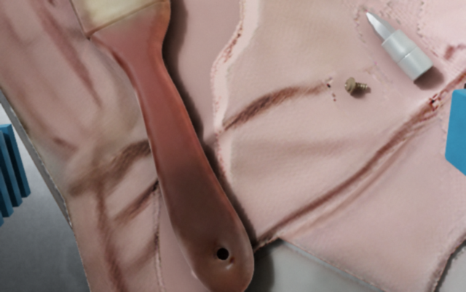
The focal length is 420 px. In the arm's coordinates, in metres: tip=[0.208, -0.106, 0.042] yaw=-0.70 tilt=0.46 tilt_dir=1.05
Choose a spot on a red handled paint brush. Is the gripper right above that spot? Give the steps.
Red handled paint brush: at (200, 241)
Where the gripper would land: (254, 157)
Error right in the picture ≈ -0.023 m
Error up in the picture ≈ -0.032 m
Picture right, in the arm's axes = (cos(yaw), sin(yaw)) = (cos(-0.70), sin(-0.70)) = (0.765, -0.644)
Picture up, in the arm's axes = (-sin(yaw), cos(yaw)) = (0.644, 0.765)
Move = error right × picture right + error up × picture up = -0.023 × (0.765, -0.644) + (-0.032) × (0.644, 0.765) = (-0.038, -0.010) m
Target = tip + move = (0.208, -0.106) + (-0.038, -0.010) = (0.170, -0.116) m
Distance to move = √((-0.038)² + (-0.010)²) = 0.039 m
Lined up (within 0.02 m)? 0.039 ≥ 0.02, so no
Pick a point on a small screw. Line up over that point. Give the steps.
Small screw: at (351, 82)
Where the gripper would land: (254, 157)
Error right in the picture ≈ 0.042 m
Error up in the picture ≈ 0.026 m
Picture right, in the arm's axes = (cos(yaw), sin(yaw)) = (cos(-0.70), sin(-0.70)) = (0.765, -0.644)
Picture up, in the arm's axes = (-sin(yaw), cos(yaw)) = (0.644, 0.765)
Move = error right × picture right + error up × picture up = 0.042 × (0.765, -0.644) + 0.026 × (0.644, 0.765) = (0.049, -0.007) m
Target = tip + move = (0.208, -0.106) + (0.049, -0.007) = (0.257, -0.113) m
Distance to move = √(0.049² + (-0.007)²) = 0.049 m
Lined up before moving (within 0.02 m)? 0.049 ≥ 0.02, so no
